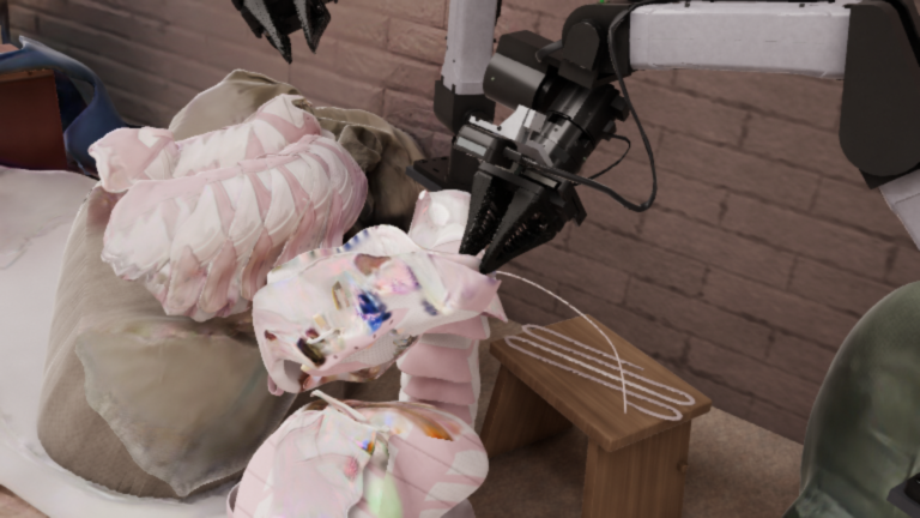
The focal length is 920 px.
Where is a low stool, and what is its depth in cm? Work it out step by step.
Location: (623, 456)
Opposite edges: (500, 363), (684, 478)
Span in pixels = √((684 − 500)² + (478 − 363)²) = 217 px
Actual span ≈ 29.4 cm
Depth = focal length × actual span / span in pixels = 920 × 29.4 / 217 = 124.6 cm
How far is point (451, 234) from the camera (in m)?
0.983
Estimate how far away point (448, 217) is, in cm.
103.4
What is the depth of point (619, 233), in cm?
154.3
